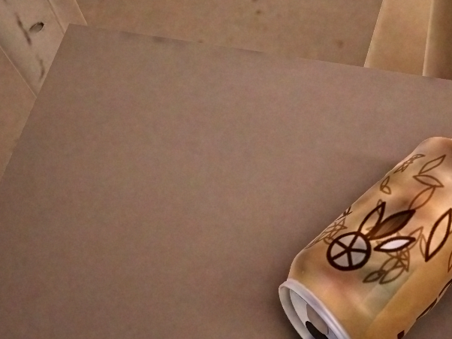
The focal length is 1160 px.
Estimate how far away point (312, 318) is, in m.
0.552
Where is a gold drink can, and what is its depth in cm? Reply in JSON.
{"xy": [338, 276], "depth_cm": 53.3}
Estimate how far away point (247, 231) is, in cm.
62.2
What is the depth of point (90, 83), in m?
0.681
